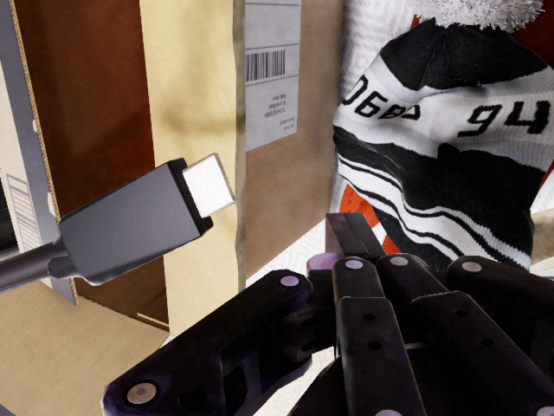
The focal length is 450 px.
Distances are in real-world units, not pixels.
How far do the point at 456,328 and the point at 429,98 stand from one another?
0.238 meters

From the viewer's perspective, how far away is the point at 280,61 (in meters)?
0.333

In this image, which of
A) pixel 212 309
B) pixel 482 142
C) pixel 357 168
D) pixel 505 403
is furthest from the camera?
pixel 357 168

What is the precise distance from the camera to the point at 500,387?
76 mm

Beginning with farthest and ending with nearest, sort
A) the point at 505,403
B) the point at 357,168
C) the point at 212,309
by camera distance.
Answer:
1. the point at 357,168
2. the point at 212,309
3. the point at 505,403

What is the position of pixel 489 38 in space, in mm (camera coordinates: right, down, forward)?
(138, -110, 295)

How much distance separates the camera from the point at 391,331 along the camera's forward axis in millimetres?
89

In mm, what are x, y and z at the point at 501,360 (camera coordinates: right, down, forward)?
(40, 27, 82)

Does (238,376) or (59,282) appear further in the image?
(59,282)

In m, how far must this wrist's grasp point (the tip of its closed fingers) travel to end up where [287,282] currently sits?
0.059

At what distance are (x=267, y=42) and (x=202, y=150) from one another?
142 millimetres

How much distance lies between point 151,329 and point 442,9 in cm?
28.7

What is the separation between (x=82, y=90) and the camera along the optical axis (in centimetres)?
38.9

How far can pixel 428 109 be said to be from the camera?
0.303 meters

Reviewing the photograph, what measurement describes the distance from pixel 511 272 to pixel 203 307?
16.4 cm

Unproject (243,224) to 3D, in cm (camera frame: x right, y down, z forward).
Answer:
(-1.4, 0.7, 19.5)

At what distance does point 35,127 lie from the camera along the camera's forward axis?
11.11 inches

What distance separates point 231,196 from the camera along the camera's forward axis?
0.072 meters

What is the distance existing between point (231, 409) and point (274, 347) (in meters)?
0.027

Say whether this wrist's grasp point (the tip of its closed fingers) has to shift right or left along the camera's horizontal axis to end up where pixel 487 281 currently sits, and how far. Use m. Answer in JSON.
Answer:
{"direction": "right", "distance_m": 0.029}

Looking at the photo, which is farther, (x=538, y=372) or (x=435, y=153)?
(x=435, y=153)

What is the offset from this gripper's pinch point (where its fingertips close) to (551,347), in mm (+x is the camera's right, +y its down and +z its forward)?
(41, 22, -62)

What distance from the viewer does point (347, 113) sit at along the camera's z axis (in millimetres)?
364

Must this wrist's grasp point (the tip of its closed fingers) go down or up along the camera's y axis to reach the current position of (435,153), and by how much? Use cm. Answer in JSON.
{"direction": "up", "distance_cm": 4.9}

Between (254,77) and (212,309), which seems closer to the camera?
(212,309)

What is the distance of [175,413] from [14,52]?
26.8 cm

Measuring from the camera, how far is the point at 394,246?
40.3 centimetres
